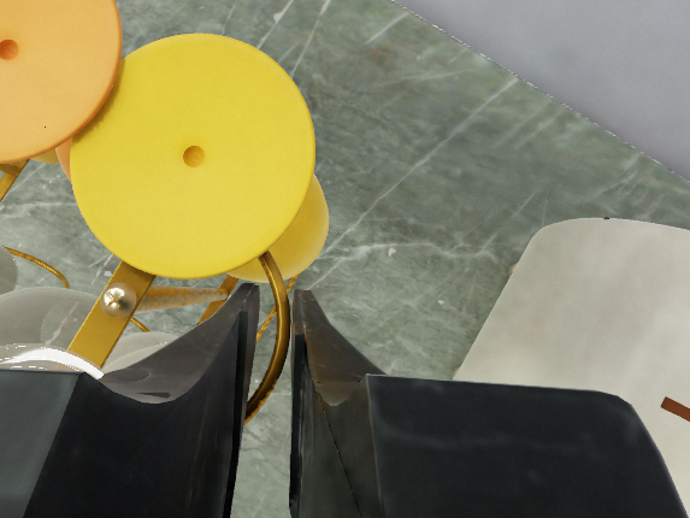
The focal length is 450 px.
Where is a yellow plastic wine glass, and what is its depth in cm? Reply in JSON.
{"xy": [169, 204], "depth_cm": 13.7}
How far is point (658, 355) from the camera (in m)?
0.264
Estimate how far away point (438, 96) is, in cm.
52.2
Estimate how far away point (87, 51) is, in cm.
13.9
